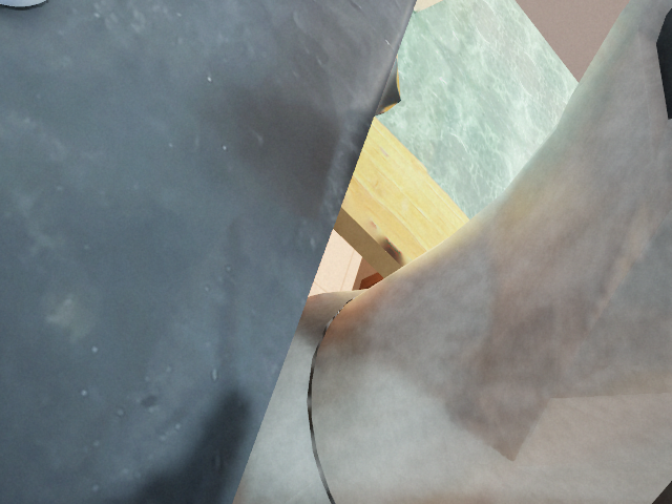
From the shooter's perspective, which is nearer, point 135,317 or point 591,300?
point 591,300

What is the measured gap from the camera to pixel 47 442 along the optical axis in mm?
252

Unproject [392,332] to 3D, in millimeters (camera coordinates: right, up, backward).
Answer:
(30, -43, -377)

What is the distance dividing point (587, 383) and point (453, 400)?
0.088m

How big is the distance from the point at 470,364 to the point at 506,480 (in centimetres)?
5.1

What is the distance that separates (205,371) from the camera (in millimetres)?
309

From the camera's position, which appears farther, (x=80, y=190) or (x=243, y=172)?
(x=243, y=172)

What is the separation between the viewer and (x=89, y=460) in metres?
0.260

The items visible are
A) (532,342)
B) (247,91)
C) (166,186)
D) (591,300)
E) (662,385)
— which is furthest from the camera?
(247,91)

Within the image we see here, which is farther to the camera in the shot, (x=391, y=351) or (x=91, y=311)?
(x=391, y=351)

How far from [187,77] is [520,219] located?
0.185 meters

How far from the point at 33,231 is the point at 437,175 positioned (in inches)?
25.44

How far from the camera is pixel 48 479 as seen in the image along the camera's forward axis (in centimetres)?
24.8

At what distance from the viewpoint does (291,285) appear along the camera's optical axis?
364 mm

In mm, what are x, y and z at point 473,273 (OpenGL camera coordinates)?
(68, -11, -348)

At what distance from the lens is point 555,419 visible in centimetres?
26.7

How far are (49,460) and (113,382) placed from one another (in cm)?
3.8

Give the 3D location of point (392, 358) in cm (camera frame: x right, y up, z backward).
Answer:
(2.9, -5.6, -36.8)

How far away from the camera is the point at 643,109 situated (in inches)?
10.14

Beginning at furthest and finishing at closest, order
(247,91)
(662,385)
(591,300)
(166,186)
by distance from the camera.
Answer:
(247,91) > (166,186) > (591,300) > (662,385)

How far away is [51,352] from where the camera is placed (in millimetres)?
266

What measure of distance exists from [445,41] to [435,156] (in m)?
0.236

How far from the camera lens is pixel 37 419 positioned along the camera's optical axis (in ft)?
0.830
